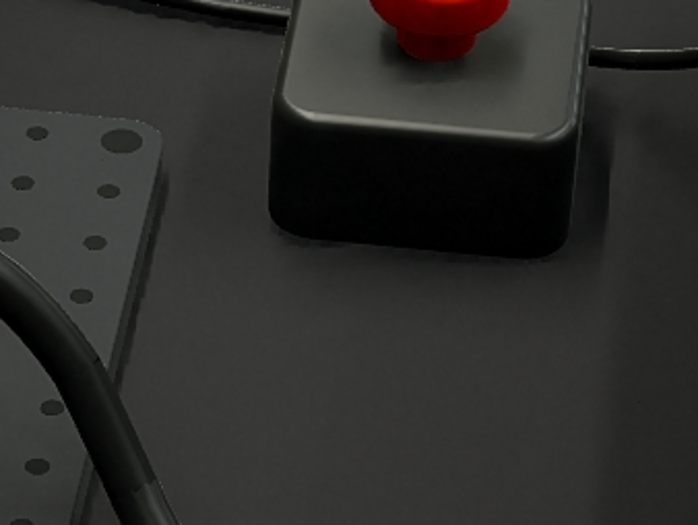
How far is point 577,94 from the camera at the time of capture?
1.281m

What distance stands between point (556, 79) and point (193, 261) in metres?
0.119

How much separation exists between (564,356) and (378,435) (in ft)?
0.215

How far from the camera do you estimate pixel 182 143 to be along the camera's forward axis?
1.329 meters

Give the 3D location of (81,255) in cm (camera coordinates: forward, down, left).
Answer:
(126.1, -0.2, 7.7)

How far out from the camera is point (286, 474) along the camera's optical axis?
1207 millimetres

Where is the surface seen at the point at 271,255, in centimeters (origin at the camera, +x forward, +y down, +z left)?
(128.6, -0.2, 2.3)

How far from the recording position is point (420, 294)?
127.4cm

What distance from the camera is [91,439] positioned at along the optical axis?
1.151 m

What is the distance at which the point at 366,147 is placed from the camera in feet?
4.159

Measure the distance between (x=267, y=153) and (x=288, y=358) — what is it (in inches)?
3.91

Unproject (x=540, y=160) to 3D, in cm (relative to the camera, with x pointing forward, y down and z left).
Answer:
(126.4, -2.9, -5.5)

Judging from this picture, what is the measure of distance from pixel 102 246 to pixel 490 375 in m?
0.119

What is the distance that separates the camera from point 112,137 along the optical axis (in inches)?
51.49

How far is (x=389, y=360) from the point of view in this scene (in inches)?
49.15

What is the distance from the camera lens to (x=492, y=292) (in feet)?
4.186

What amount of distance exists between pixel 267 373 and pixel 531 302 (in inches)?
3.33

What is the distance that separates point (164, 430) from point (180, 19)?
0.668 feet
